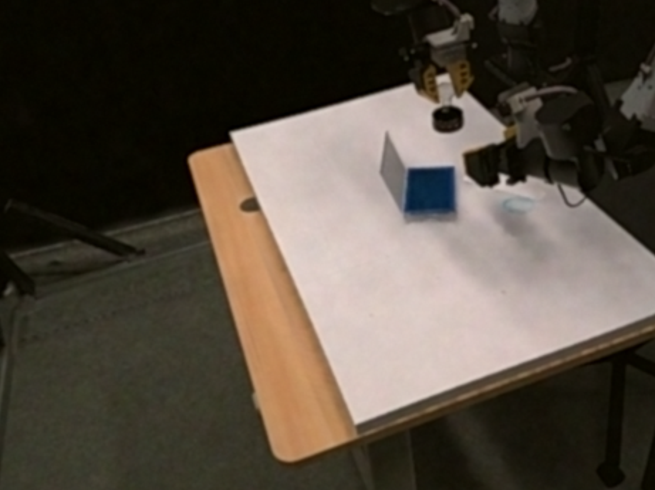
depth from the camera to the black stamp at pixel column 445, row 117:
43 inches
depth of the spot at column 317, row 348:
37 inches
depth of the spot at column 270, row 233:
46 inches
